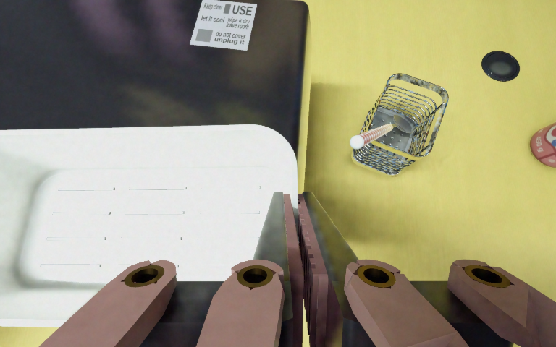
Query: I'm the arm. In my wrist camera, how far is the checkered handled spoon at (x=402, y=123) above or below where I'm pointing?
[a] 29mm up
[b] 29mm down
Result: [a] 29mm up
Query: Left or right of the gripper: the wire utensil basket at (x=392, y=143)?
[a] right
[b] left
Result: [a] right
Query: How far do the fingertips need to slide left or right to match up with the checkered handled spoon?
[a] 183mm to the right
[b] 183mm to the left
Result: [a] 183mm to the right
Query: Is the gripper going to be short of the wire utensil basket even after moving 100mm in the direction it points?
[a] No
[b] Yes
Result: [b] Yes
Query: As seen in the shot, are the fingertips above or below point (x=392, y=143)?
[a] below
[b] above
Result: [a] below
